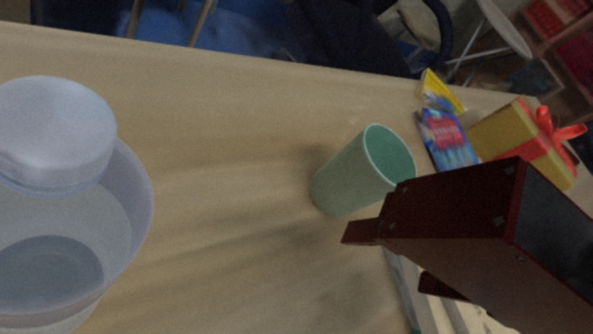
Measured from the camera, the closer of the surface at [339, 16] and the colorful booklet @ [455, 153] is the colorful booklet @ [455, 153].
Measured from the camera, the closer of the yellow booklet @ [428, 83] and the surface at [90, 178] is the surface at [90, 178].
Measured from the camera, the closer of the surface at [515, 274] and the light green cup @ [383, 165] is the surface at [515, 274].
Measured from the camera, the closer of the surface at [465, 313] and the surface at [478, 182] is the surface at [478, 182].
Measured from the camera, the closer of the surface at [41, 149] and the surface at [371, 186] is the surface at [41, 149].
